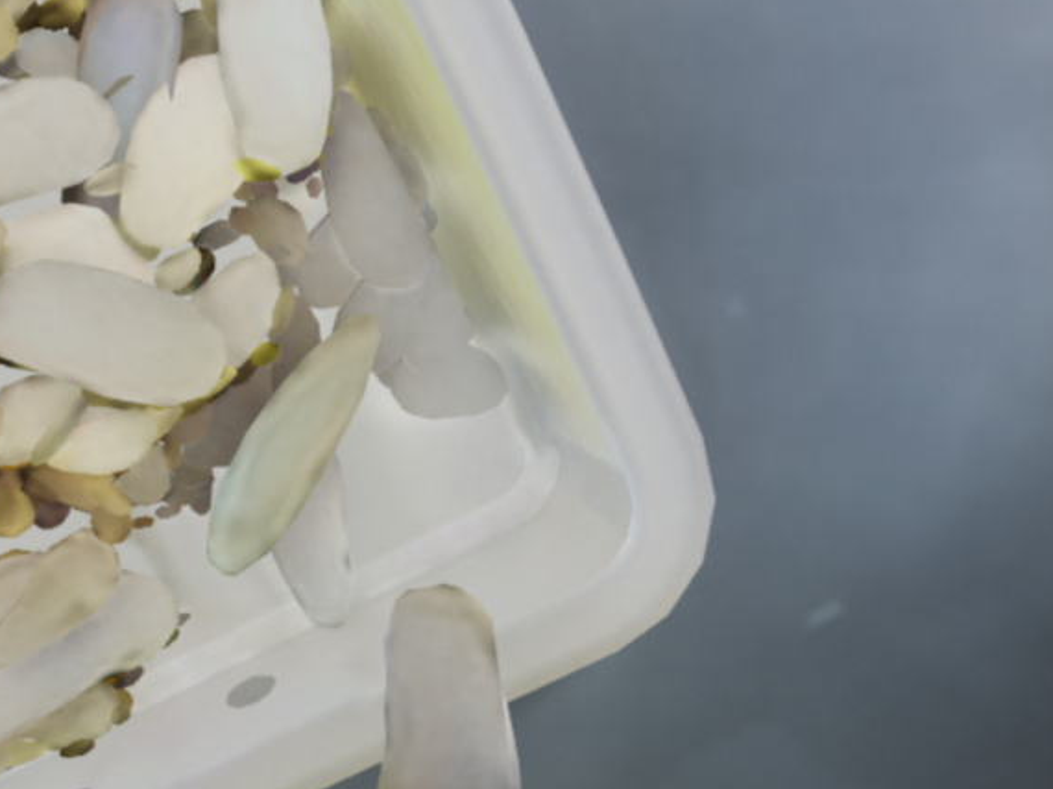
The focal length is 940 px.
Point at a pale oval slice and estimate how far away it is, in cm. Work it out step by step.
Location: (41, 324)
Endpoints: (68, 382), (111, 269)
Apparent span = √((111 - 68)² + (382 - 269)²) = 121 px
Physical span ≈ 1.7 cm
Distance from the camera = focal length × physical span / apparent span = 940 × 1.7 / 121 = 13.2 cm
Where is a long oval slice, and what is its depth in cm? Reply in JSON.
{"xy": [453, 728], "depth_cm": 11.2}
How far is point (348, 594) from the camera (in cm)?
16.7
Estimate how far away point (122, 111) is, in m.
0.140
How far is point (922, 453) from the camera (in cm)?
17.3
